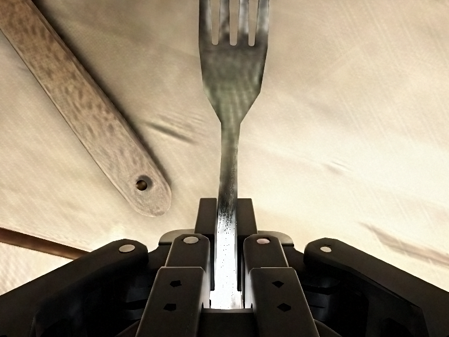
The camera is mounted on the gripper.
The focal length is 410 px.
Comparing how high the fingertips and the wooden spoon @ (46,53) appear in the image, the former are lower.
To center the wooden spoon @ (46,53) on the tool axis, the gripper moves 8.9 cm to the left and 6.7 cm up.
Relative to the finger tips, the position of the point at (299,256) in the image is lower.
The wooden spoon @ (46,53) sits 12.3 cm from the gripper's fingertips.
